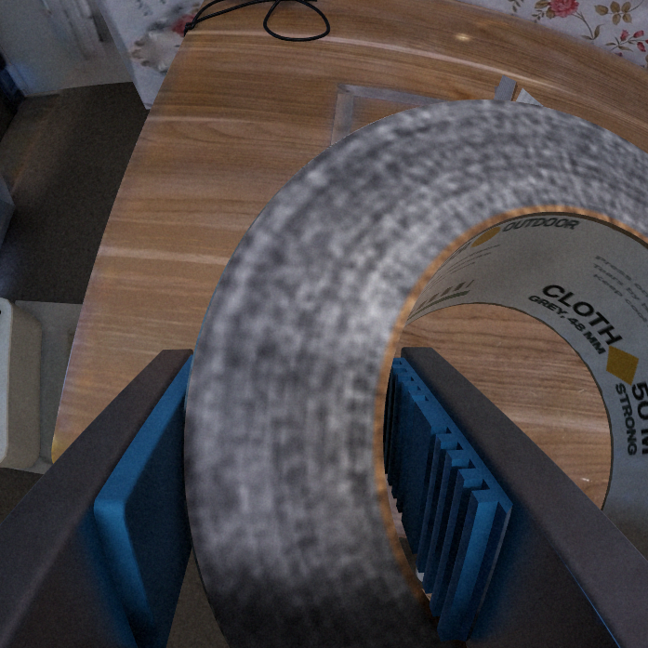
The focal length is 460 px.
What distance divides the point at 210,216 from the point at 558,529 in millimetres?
428

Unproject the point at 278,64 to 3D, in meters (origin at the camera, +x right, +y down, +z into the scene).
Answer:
(-0.050, -0.317, 0.496)

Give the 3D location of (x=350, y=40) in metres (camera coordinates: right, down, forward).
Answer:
(0.038, -0.370, 0.519)

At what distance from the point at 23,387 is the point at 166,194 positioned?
3.297 ft

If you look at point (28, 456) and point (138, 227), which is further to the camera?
point (28, 456)

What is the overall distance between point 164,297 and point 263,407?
1.191 feet

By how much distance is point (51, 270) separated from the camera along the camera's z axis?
4.327 feet

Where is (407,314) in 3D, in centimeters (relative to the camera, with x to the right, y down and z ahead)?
(1.2, -0.1, 6.4)

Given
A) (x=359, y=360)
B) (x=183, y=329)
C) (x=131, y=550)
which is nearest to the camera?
(x=131, y=550)

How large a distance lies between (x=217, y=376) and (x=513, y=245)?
0.201ft

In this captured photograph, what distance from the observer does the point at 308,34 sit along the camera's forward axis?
0.519 metres

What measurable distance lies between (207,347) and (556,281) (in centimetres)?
8.1

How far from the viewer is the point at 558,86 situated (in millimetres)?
527

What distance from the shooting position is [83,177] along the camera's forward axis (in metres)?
1.438

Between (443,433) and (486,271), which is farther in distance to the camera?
(486,271)

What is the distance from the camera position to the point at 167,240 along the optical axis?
1.350 feet

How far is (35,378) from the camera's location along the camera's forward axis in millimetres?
1170

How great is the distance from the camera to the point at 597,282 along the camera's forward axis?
3.57 inches

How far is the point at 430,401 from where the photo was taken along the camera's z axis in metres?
0.060

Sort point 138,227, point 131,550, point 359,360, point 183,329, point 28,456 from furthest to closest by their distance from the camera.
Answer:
point 28,456
point 138,227
point 183,329
point 359,360
point 131,550

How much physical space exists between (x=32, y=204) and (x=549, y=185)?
1769mm

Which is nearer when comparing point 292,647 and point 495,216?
point 292,647

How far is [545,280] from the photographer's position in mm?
99
